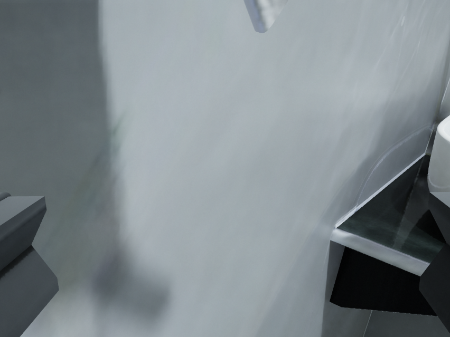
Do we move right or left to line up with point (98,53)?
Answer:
left
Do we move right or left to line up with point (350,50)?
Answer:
right
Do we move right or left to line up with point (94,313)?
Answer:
left
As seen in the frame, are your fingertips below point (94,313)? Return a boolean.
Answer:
False.
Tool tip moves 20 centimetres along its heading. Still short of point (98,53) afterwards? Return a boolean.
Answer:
False
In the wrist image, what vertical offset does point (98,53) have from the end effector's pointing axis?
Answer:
Estimate: 3.9 centimetres up.
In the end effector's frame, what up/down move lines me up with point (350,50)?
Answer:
Go 4.3 centimetres up.
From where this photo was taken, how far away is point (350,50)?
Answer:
It's roughly 43.1 centimetres from the lens.
